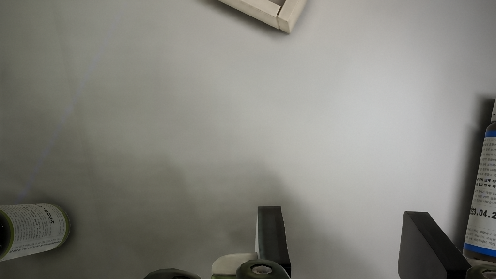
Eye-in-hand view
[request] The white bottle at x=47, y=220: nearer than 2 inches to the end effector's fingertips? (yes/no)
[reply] No
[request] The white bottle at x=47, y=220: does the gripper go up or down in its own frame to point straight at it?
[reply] In gripper coordinates, pointing straight at the white bottle at x=47, y=220 requires the gripper to move down.
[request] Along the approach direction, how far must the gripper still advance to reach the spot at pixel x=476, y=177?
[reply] 3.7 inches.
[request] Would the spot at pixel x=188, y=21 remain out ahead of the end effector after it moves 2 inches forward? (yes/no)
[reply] Yes
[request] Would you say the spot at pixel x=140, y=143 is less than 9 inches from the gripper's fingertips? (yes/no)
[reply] Yes
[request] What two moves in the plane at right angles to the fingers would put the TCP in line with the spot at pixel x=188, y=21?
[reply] Needs 2.3 inches to the left and 2.2 inches up to point at the spot at pixel x=188, y=21.
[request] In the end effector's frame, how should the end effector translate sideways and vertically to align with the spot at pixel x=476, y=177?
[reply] To line the gripper up with the spot at pixel x=476, y=177 in its own frame, it should move 3.3 inches to the right and 0.6 inches down.
